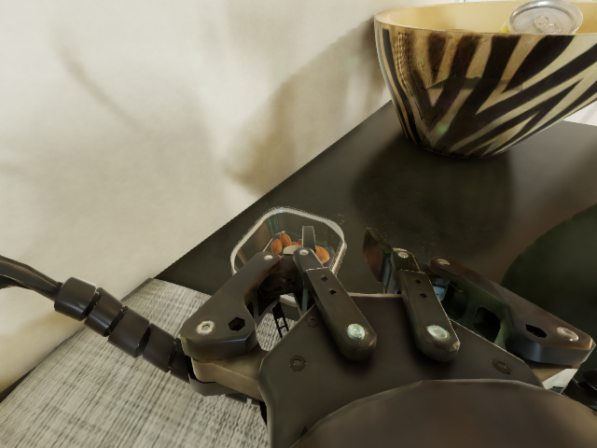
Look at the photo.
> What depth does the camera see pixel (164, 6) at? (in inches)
5.7
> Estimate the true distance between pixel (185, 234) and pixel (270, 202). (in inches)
4.2
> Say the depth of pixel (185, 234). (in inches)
9.1
